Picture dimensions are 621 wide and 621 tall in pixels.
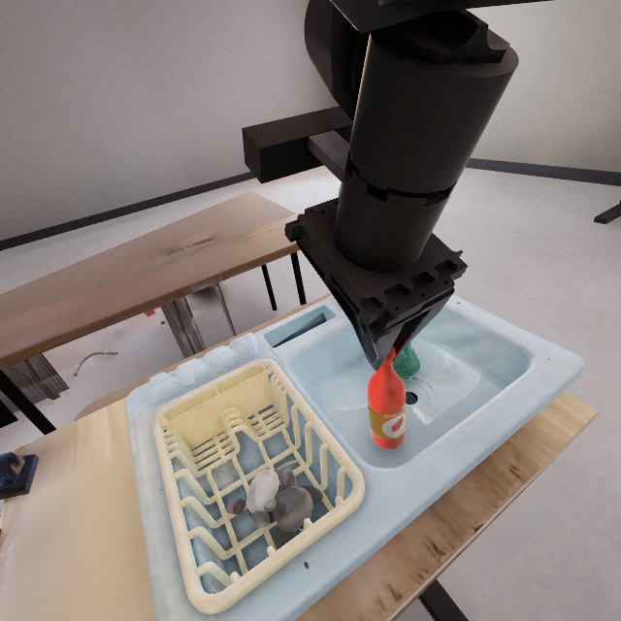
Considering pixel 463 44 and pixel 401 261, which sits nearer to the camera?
pixel 463 44

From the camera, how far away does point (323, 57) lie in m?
0.172

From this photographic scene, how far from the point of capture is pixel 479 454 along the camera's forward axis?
25.4 centimetres

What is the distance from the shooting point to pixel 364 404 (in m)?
0.375

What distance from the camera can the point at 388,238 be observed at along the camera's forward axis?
17.5 cm

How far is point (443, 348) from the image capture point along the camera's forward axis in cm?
42.4

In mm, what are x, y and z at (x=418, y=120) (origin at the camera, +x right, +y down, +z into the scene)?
(41, -72, 126)

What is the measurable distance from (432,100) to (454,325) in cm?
32.7

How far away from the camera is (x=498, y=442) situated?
0.861 feet

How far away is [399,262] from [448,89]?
0.296 feet

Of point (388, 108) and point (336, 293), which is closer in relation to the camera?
point (388, 108)

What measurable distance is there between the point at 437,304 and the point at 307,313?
0.246m

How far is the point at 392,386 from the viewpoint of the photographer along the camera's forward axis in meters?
0.274

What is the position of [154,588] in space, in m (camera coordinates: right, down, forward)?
(-0.100, 0.178, 0.214)

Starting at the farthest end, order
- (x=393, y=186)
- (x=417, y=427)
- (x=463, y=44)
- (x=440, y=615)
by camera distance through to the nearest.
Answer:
(x=440, y=615)
(x=417, y=427)
(x=393, y=186)
(x=463, y=44)

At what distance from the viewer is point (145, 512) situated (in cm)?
25.5

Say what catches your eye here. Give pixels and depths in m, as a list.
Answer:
- red bottle (384, 427): 0.294 m
- yellow dish rack (226, 407): 0.341 m

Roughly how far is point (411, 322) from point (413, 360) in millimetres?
160
